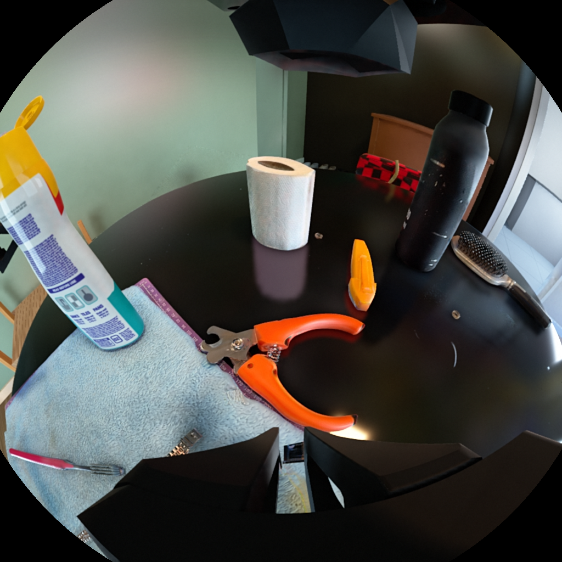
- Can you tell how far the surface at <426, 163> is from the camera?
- 19.2 cm
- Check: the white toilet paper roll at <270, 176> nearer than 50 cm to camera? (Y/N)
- Y
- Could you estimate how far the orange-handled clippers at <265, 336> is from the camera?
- 18.9 cm
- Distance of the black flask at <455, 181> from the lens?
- 16.7 cm
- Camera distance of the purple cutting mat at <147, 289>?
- 23.4 cm
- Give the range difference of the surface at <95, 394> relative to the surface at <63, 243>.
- 4.6 cm
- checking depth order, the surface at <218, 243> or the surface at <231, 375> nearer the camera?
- the surface at <231, 375>
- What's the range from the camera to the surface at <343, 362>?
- 18.6 cm
